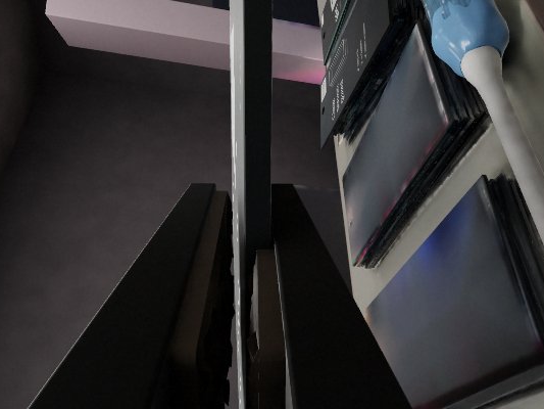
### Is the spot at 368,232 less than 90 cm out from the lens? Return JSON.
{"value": true}

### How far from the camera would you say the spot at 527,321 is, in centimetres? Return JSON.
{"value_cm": 21.5}

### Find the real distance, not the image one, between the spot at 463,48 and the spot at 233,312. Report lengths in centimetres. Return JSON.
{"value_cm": 23.6}

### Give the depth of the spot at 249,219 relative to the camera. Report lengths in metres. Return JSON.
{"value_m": 0.052}

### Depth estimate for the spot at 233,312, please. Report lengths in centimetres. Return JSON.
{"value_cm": 8.2}

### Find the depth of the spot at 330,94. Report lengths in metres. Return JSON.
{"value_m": 0.526}

